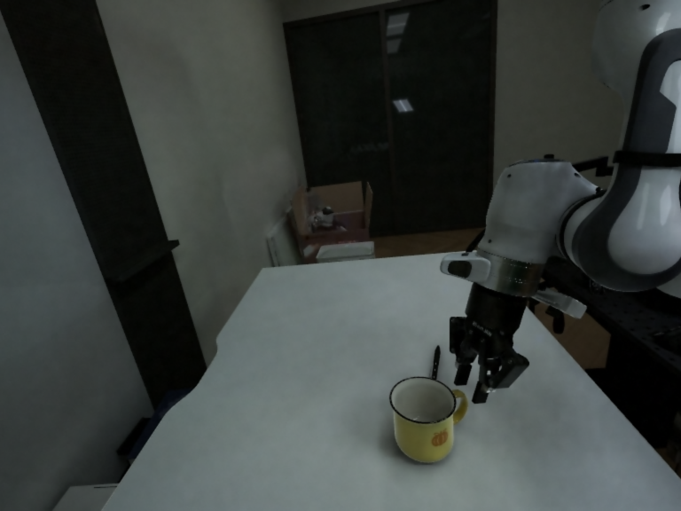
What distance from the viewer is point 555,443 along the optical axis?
1.784 ft

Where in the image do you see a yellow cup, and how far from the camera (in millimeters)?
[414,418], 598 millimeters

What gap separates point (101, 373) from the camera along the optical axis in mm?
886

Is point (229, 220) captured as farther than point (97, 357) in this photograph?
Yes

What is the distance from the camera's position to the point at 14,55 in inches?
28.66

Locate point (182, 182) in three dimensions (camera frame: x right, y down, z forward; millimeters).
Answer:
(-612, -282, 1343)

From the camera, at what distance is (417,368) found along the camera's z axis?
2.396 feet

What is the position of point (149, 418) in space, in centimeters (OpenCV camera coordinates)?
(-55.7, 47.2, 101.0)

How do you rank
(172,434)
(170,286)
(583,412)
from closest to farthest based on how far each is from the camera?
1. (583,412)
2. (172,434)
3. (170,286)

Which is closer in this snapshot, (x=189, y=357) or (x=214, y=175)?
(x=189, y=357)

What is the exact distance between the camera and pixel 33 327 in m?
0.720

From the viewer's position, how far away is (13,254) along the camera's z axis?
69.3 centimetres

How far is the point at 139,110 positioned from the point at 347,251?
52.09 inches

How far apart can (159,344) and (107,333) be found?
22.1cm

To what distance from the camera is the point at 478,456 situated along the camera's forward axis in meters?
0.535

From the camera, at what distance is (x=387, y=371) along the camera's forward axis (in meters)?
0.732

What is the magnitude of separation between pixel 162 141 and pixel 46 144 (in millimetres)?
480

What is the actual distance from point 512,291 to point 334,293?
2.193ft
